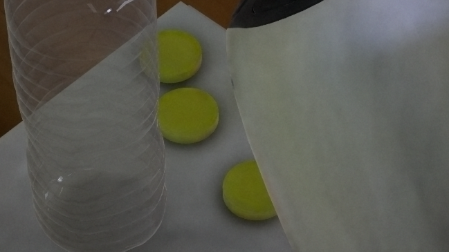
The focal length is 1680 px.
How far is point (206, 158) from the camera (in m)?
0.834
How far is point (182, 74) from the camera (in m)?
0.865
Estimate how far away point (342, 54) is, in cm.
44.6
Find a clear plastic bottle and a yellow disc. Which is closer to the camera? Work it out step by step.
Clear plastic bottle: at (111, 202), depth: about 75.6 cm
Yellow disc: at (177, 124), depth: about 84.1 cm
Depths: 75.6 < 84.1
Answer: clear plastic bottle
